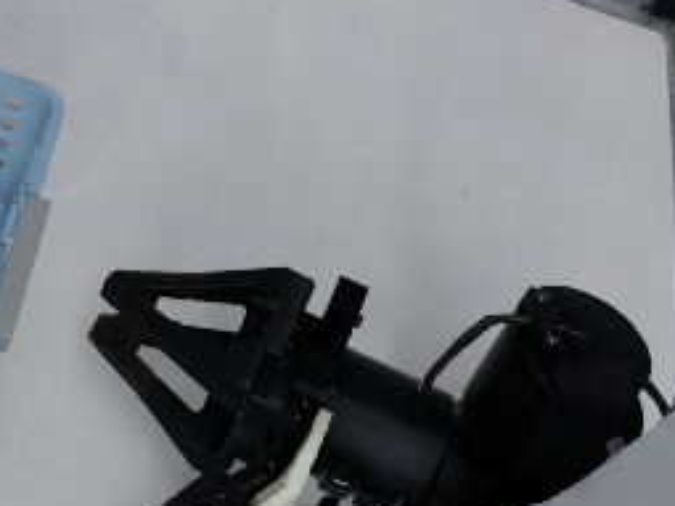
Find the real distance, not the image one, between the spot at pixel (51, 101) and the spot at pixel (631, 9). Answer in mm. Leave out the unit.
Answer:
515
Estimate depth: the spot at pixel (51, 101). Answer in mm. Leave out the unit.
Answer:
676
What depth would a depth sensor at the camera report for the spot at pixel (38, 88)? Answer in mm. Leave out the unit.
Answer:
677
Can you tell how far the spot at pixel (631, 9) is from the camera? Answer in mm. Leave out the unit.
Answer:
1045
